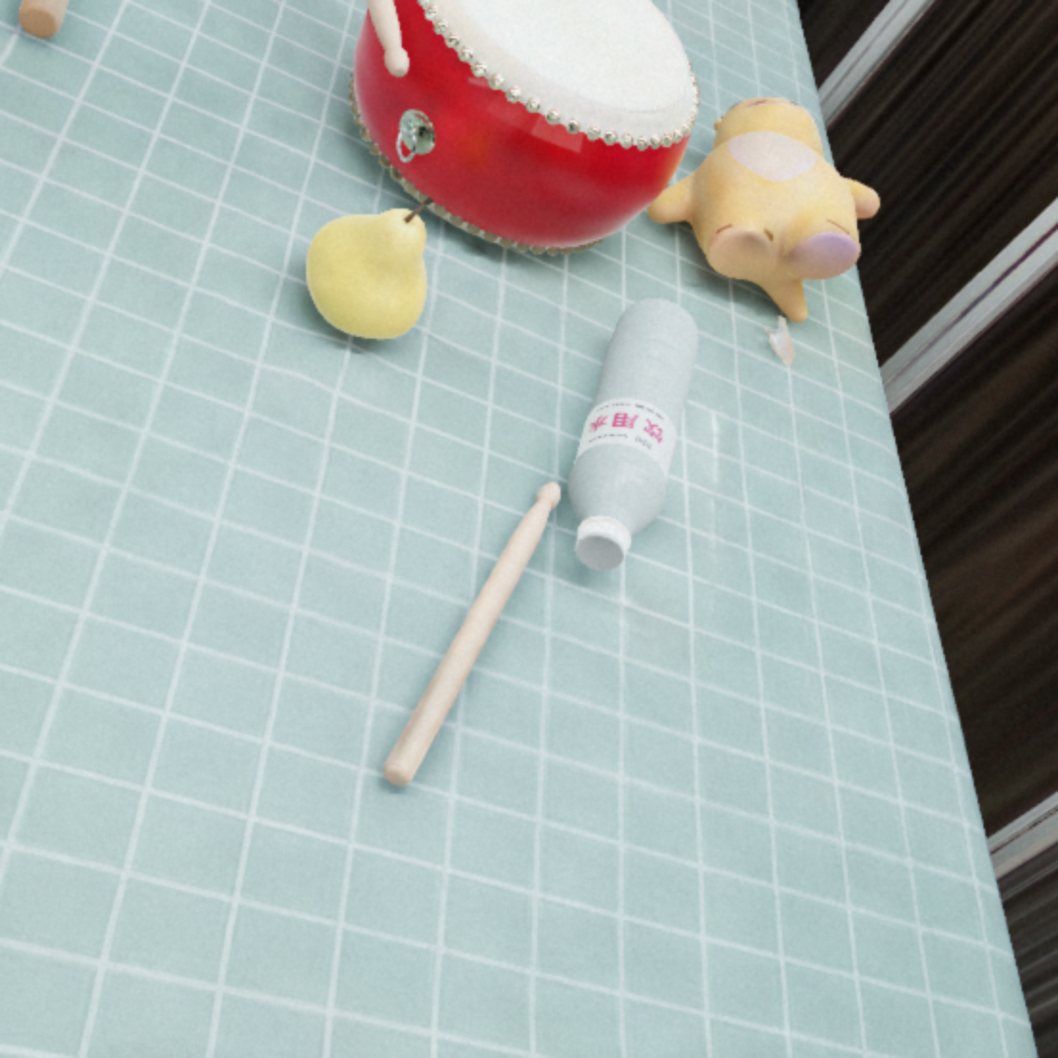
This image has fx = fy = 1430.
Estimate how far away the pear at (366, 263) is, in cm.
84.4
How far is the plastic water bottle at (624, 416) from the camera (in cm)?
89.6
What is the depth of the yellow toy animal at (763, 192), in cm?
111.4
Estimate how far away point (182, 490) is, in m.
0.745
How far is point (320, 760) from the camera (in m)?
0.690
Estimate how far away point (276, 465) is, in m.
0.788
